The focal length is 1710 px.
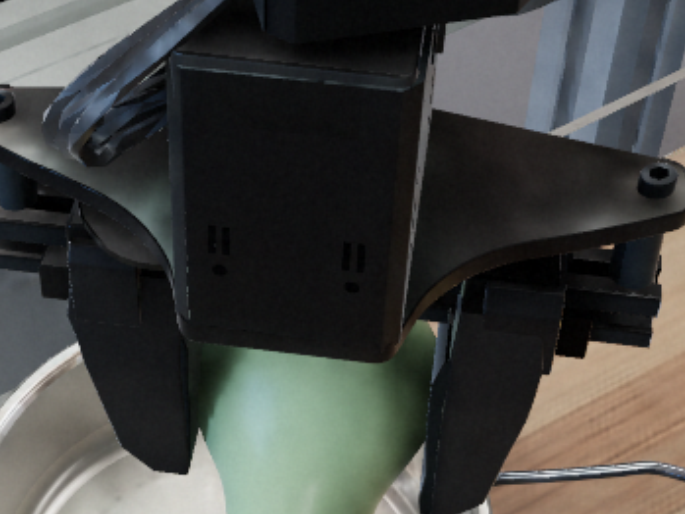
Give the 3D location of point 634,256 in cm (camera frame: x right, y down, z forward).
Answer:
(4.0, 0.0, 23.6)

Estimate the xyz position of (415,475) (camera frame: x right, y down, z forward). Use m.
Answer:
(0.014, 0.043, 0.334)

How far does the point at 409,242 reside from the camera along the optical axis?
19.8 cm

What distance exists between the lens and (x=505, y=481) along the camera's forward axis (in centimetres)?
31.1

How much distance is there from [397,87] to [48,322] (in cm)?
47.0

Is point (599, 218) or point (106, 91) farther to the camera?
point (599, 218)

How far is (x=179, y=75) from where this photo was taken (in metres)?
0.182

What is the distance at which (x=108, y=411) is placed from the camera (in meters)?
0.263

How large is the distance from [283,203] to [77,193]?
0.045m

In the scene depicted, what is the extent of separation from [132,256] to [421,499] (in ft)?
0.219

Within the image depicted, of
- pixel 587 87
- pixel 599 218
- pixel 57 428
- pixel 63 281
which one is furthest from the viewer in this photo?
pixel 587 87

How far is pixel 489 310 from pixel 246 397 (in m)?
0.045

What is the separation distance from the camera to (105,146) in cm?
20.6

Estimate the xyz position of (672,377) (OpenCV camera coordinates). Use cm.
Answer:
(6.9, 2.5, 36.2)

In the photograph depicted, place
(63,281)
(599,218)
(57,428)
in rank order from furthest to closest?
1. (57,428)
2. (63,281)
3. (599,218)

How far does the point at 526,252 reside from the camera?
22.3 centimetres

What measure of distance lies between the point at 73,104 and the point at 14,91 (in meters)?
0.054

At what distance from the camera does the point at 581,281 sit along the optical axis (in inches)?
9.50

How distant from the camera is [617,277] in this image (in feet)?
0.789

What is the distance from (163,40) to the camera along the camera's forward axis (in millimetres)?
180

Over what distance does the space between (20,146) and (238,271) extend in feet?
0.151

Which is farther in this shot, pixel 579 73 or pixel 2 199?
pixel 579 73

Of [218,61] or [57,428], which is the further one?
[57,428]
